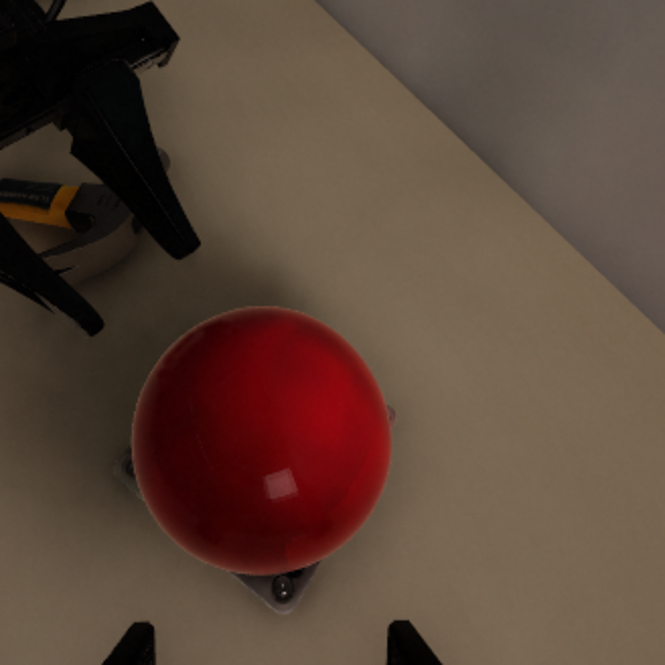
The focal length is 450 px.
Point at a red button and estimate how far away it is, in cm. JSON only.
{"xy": [276, 394], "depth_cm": 13.0}
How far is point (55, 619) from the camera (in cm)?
16.0
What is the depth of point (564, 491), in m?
0.190
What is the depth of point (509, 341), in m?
0.232
